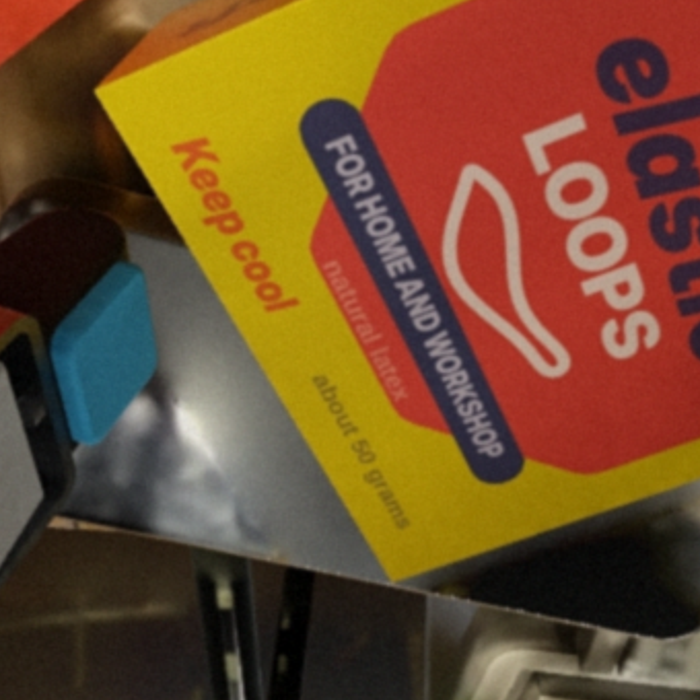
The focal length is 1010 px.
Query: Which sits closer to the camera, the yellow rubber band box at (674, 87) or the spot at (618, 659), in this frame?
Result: the yellow rubber band box at (674, 87)
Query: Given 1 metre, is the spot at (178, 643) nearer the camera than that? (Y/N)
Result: Y
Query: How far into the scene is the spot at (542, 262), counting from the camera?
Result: about 0.118 metres
